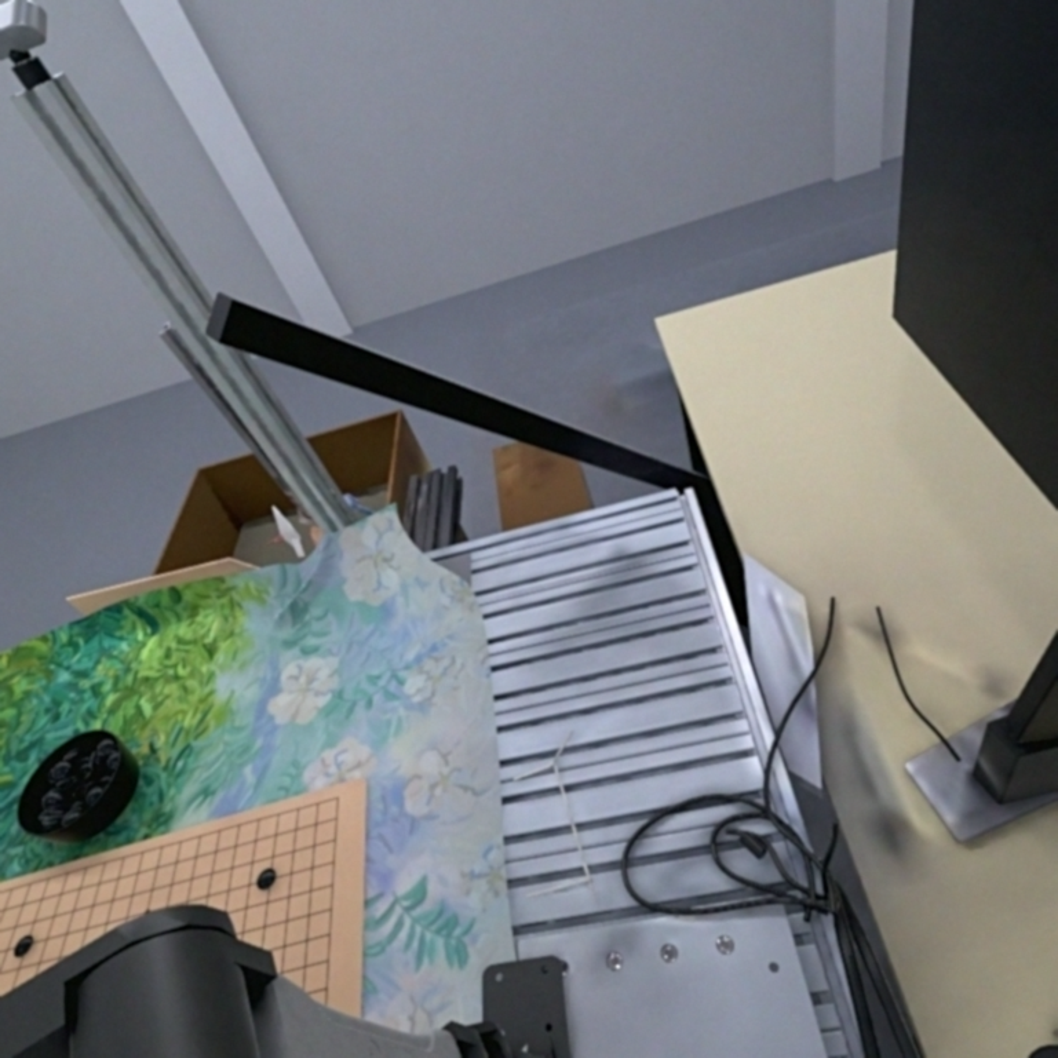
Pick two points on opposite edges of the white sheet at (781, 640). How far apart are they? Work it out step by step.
True span ~ 6.0 cm
Edge pixels: (752, 644), (809, 638)
Apparent span = sqrt((809 - 752)**2 + (644 - 638)**2) = 57 px
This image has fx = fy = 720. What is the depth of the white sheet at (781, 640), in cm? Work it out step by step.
Distance = focal length * true span / apparent span = 720 * 6.0 / 57 = 75.8 cm
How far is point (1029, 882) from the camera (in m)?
0.602
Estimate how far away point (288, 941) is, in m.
0.687
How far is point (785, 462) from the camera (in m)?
1.009
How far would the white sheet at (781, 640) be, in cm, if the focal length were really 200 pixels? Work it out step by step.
Distance = focal length * true span / apparent span = 200 * 6.0 / 57 = 21.1 cm
